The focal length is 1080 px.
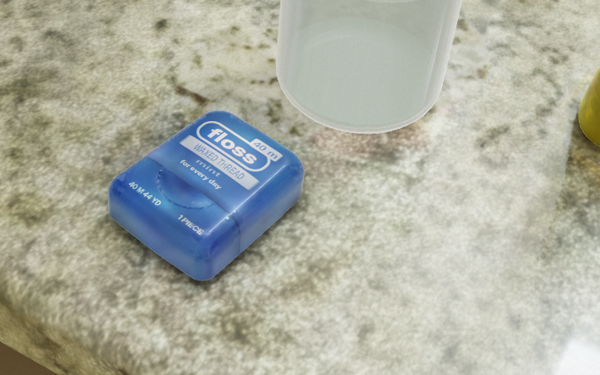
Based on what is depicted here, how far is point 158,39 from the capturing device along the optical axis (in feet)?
1.276

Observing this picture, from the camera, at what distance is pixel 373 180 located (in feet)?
1.146

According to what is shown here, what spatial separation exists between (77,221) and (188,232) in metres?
0.043

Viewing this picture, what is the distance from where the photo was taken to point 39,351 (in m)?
0.324

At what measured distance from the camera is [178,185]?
0.317 m

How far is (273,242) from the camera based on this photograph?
1.078 ft

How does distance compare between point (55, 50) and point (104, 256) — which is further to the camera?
point (55, 50)

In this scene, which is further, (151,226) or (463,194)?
(463,194)

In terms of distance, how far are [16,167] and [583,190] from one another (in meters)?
0.183

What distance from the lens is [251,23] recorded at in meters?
0.399

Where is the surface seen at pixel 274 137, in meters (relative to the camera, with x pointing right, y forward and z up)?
(-0.008, 0.359, 0.017)

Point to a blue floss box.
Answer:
(195, 198)

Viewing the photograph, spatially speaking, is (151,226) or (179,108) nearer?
(151,226)

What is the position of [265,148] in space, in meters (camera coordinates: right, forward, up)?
(-0.011, 0.330, 0.012)

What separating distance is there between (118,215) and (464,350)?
109mm

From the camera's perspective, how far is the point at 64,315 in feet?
1.010

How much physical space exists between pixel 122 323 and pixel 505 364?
4.30 inches

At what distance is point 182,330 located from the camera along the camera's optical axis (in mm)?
305
